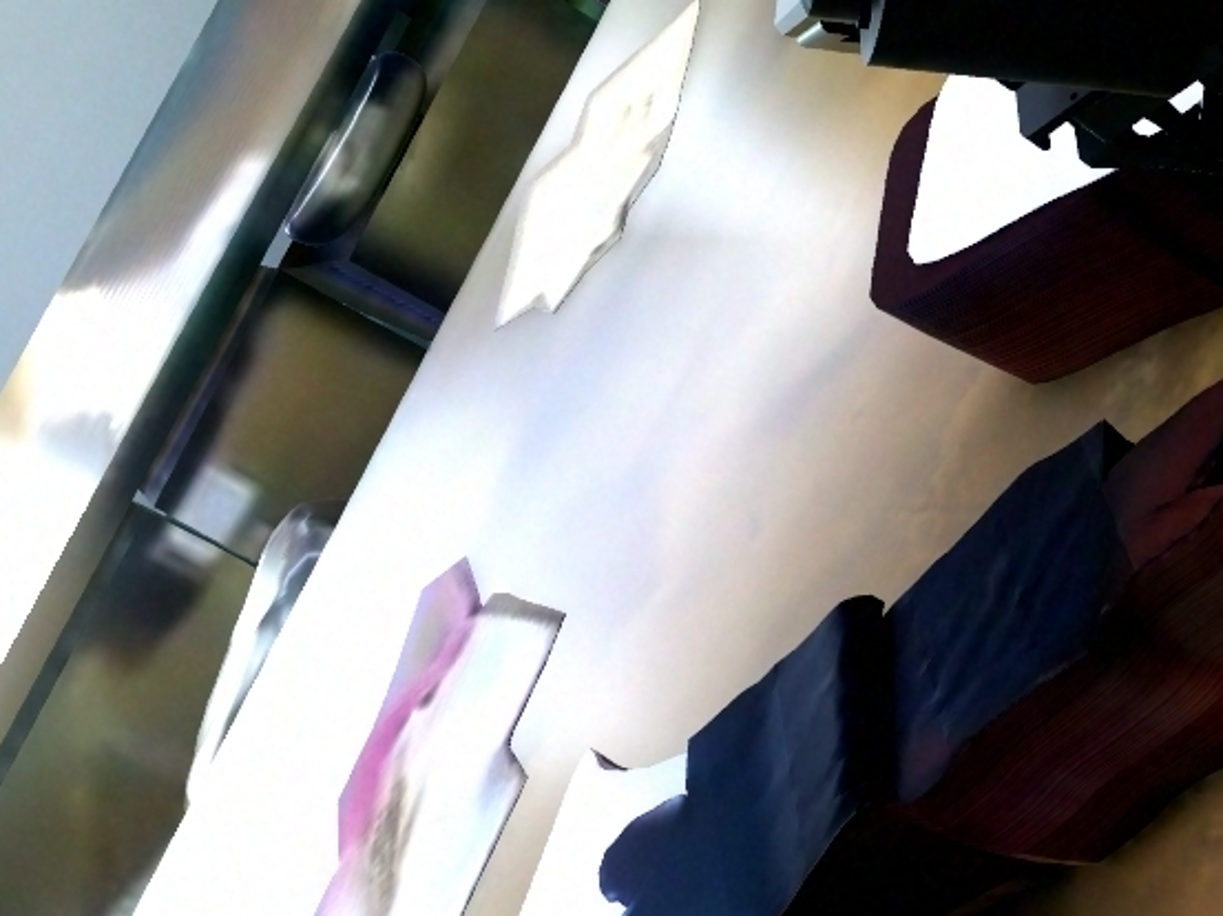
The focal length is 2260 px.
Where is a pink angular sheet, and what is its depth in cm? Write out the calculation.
Pixel: (458, 596)
Edge pixels: (337, 805), (469, 566)
Size in the image = √((469 − 337)² + (805 − 566)²) = 273 px
True size ≈ 22.6 cm
Distance = focal length × true size ÷ size in the image = 2260 × 22.6 ÷ 273 = 187.1 cm
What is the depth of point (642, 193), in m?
1.99
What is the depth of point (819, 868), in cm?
105.1
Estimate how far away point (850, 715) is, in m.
1.05
